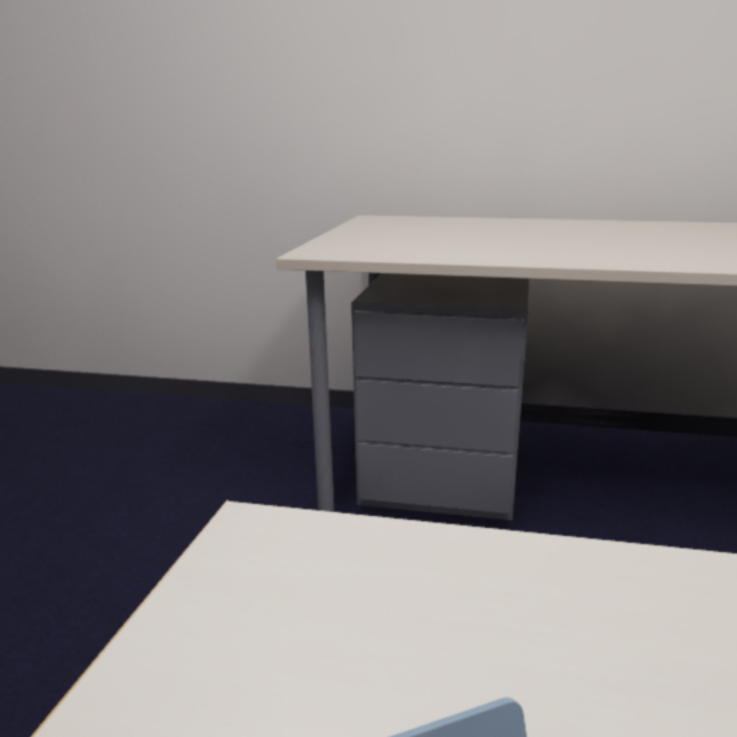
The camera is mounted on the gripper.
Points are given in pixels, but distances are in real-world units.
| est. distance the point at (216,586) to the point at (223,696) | 98 mm. |
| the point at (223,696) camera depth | 358 mm. |
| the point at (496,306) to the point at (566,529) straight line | 648 mm. |
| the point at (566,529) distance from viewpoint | 1776 mm. |
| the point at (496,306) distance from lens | 1615 mm. |
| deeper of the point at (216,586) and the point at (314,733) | The point at (216,586). |
